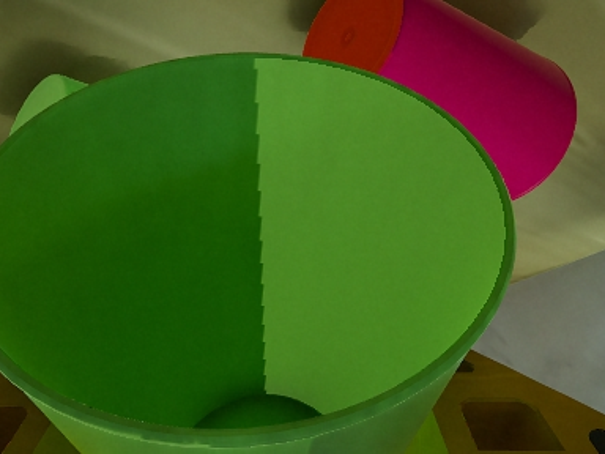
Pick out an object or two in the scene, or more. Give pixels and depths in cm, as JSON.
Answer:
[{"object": "green cup", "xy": [77, 278], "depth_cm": 8.7}]

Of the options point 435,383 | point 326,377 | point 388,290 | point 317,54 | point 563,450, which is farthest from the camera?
point 317,54

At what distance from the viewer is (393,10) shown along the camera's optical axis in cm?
16.2

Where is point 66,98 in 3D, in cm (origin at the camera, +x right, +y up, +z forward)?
(-3.1, 1.7, 7.8)

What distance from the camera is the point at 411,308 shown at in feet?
0.305

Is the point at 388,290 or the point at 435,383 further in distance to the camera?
the point at 388,290

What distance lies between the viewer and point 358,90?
0.282ft

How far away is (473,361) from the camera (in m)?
0.094

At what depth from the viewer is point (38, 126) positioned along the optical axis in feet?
0.246

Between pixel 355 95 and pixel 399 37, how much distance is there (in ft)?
0.263

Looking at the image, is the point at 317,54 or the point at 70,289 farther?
the point at 317,54

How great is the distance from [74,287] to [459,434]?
0.058 m

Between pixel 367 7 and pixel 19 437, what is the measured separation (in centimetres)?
14.1

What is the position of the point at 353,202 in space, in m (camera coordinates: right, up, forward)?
(0.008, 0.004, 0.097)

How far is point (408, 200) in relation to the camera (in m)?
0.088

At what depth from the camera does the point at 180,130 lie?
92 millimetres

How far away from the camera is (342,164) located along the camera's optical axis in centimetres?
9.5
